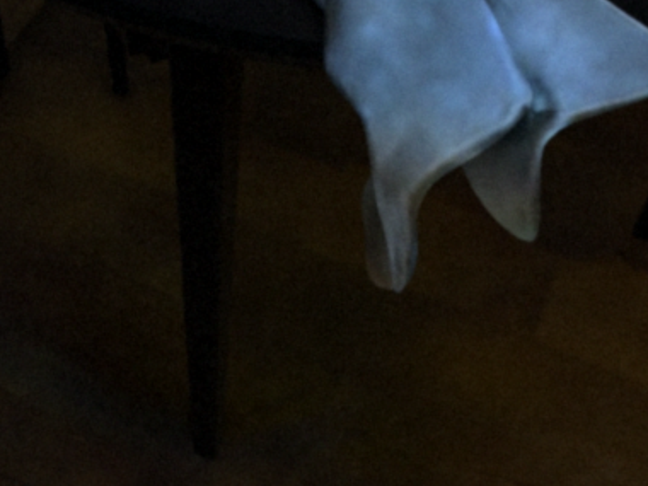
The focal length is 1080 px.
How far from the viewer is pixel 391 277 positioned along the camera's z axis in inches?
29.67

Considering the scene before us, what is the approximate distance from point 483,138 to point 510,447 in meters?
0.769

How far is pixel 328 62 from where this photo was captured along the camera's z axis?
63.8cm

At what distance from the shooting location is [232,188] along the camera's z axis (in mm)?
900

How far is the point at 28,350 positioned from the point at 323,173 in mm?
483

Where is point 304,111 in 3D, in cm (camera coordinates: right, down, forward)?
(-2.9, -19.6, 162.1)

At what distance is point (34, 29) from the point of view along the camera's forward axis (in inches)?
65.92

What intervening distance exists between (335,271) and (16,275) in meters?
0.421

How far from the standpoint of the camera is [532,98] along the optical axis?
65.7cm

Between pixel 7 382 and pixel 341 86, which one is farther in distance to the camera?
pixel 7 382

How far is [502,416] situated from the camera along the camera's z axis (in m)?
1.354

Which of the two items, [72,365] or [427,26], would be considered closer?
[427,26]

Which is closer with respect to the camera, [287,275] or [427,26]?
[427,26]

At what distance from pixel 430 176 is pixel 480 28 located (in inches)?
3.68

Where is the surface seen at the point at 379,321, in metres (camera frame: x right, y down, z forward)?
(0.072, 0.102, 1.420)

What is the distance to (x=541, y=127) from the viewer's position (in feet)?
2.121

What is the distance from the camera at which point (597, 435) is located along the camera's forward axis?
135.0cm
